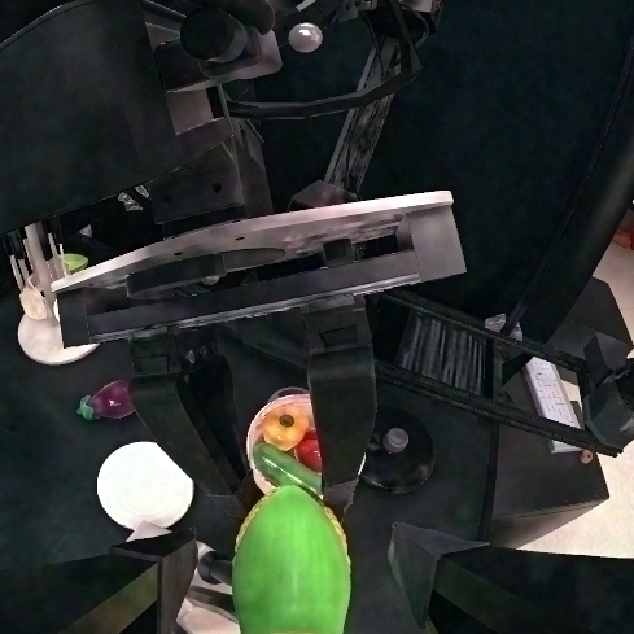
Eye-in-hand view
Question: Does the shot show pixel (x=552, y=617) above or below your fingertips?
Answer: Below.

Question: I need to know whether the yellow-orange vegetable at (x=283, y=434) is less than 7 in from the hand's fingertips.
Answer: No.

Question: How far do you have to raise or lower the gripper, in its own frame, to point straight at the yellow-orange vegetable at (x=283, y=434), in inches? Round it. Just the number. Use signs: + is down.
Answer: +3

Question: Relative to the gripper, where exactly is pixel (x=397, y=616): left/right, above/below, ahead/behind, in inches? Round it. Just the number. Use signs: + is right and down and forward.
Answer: [+4, +10, +7]

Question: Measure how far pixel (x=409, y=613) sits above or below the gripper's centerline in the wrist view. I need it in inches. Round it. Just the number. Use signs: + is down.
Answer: +10

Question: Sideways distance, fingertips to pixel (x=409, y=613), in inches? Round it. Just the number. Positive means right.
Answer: +4

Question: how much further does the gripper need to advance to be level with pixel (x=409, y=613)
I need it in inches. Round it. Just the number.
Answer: 7

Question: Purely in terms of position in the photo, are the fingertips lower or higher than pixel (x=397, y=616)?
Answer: Higher.

